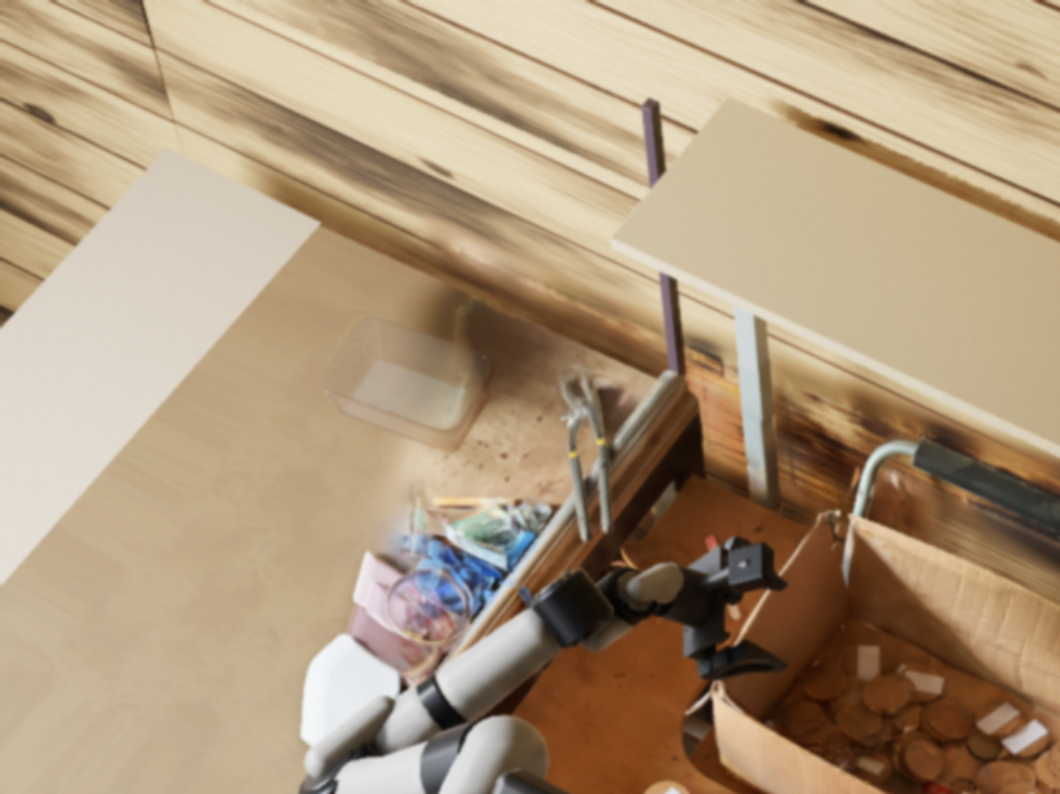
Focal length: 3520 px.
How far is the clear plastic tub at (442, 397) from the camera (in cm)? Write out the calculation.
Physical size: about 17.5 cm
Edges: (334, 358), (483, 408)
Size in the image = sqrt((483 - 334)^2 + (408 - 358)^2) = 157 px
Distance from the camera = focal length * physical size / size in the image = 3520 * 17.5 / 157 = 392.4 cm
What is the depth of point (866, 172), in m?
3.423
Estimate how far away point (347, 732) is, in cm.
344.5
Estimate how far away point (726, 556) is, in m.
3.534
